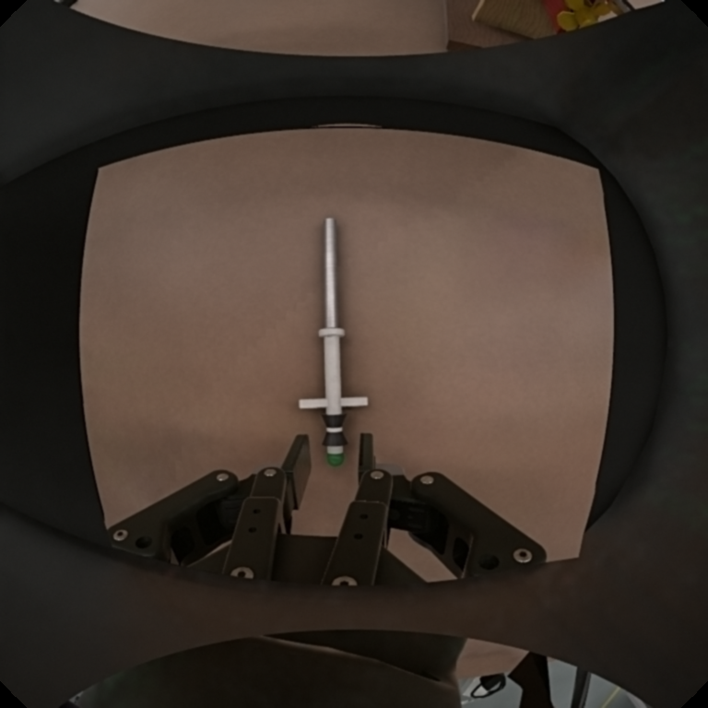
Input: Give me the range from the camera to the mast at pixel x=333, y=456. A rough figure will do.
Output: It's roughly 0.18 metres from the lens.
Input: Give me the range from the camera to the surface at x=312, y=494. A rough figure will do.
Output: It's roughly 0.20 metres from the lens.
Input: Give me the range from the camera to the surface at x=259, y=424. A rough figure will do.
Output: It's roughly 0.20 metres from the lens.
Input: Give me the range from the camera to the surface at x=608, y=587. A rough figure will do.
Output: It's roughly 0.01 metres from the lens.
